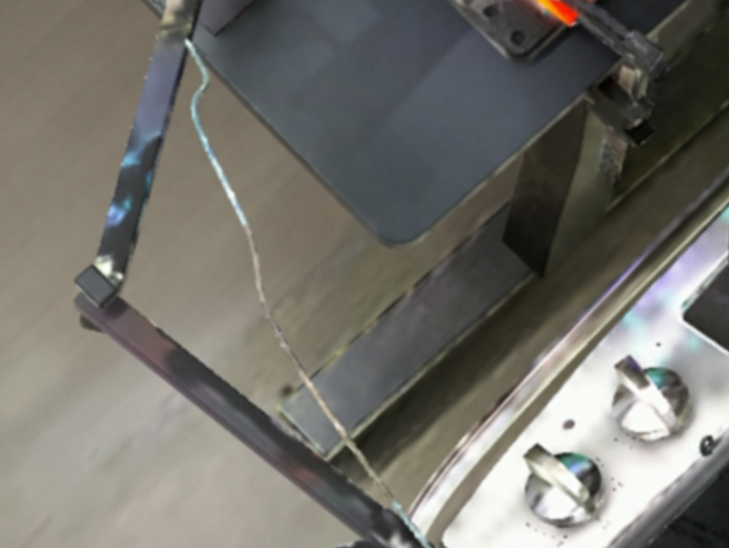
Point (x=525, y=383) is at a depth of 2.20 m.
The distance separating point (x=651, y=516) and the stove knob @ (x=660, y=400) is roughly 0.07 m.
Taking point (x=651, y=516) as the reference, point (x=119, y=63) is farther away by 1.08 m.
When point (x=682, y=518) and point (x=311, y=354) are compared by camera distance, the farther is point (x=311, y=354).
From the look of it, the stove knob @ (x=660, y=400) is 2.00 m from the camera.
The real-world distance between point (x=682, y=518) and point (x=525, y=383) is approximately 0.23 m.
Point (x=417, y=535) appears at a camera distance of 1.83 m.
The z-distance from the camera to point (x=420, y=181) is 2.07 m.
